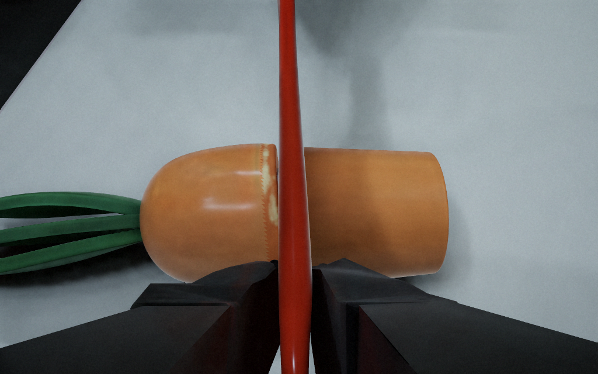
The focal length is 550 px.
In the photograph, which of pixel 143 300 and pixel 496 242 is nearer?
pixel 143 300

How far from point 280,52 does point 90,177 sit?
0.105 meters

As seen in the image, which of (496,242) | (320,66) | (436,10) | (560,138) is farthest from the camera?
(436,10)

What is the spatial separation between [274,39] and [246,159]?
111 mm

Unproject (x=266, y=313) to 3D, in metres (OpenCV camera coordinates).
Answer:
(-0.005, 0.019, 0.083)

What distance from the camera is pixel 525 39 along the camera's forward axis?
0.232m

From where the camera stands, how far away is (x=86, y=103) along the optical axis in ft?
0.676

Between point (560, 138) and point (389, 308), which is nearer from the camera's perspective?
point (389, 308)

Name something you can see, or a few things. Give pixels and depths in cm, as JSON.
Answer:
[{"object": "red knife", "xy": [291, 339], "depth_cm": 6.3}, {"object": "orange carrot", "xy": [230, 219], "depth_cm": 13.0}]

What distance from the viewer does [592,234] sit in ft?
0.552

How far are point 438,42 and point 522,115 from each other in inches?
2.01

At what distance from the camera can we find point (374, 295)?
0.068 metres

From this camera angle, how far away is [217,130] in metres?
0.197

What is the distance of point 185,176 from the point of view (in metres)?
0.135

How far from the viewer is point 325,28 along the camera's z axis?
9.34 inches

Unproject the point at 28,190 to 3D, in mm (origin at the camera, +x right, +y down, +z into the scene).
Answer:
(-88, 1, 179)

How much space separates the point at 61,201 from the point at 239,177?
0.047 metres

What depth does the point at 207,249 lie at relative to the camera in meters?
0.131
